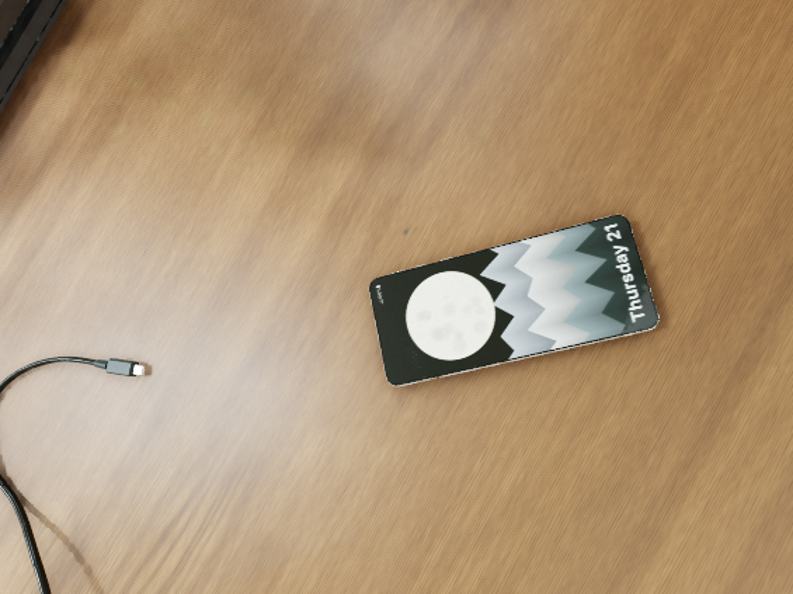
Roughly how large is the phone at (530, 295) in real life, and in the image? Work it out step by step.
Physical size ~ 16.4 cm
Endpoints: (376, 330), (643, 270)
Apparent size = sqrt((643 - 376)**2 + (330 - 270)**2) = 274 px
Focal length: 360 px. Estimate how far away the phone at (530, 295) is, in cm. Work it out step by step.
Distance from the camera = focal length * physical size / apparent size = 360 * 16.4 / 274 = 21.5 cm
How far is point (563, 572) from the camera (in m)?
0.206
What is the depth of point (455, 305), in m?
0.225
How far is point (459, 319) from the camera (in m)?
0.224
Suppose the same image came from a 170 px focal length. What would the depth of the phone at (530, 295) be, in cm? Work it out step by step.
Distance from the camera = focal length * physical size / apparent size = 170 * 16.4 / 274 = 10.2 cm
